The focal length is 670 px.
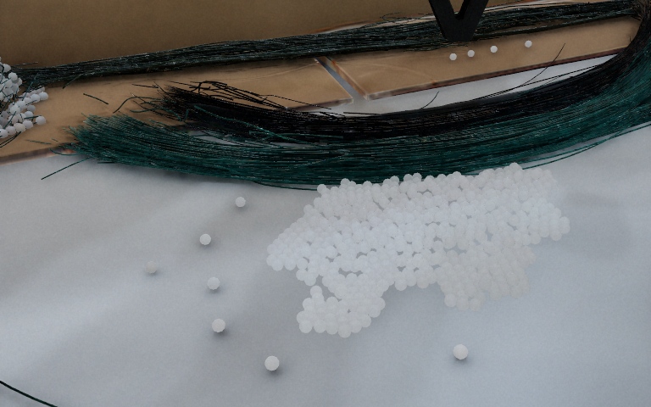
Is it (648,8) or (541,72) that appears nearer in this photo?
(541,72)

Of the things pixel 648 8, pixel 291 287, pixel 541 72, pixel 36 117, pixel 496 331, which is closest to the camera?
pixel 496 331

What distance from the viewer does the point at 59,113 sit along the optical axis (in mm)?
508

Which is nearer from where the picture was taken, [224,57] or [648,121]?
[648,121]

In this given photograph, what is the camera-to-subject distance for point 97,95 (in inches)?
21.18

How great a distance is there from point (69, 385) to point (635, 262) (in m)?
0.26

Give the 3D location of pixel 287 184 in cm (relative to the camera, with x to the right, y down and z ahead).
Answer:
(-2.3, -1.1, 40.1)

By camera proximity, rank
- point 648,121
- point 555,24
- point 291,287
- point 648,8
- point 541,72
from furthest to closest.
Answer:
point 555,24
point 648,8
point 541,72
point 648,121
point 291,287

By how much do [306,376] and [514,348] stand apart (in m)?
0.08

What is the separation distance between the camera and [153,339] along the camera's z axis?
28.6 cm

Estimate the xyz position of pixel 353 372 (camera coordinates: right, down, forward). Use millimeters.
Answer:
(11, 66, 262)

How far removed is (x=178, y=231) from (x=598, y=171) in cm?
24.3

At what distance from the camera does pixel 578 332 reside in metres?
0.27

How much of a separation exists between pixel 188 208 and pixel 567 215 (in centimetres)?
20.8

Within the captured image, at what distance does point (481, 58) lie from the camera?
1.849 ft

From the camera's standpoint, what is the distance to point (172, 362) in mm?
273

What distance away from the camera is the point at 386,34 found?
59.9 centimetres

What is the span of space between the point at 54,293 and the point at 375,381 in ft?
0.54

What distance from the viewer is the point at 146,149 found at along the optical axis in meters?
0.42

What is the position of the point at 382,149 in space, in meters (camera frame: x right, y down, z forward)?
(0.035, -0.033, 0.412)

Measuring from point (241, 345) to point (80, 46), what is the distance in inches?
16.58

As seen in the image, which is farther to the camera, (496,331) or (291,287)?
(291,287)

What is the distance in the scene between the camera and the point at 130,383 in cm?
26.4
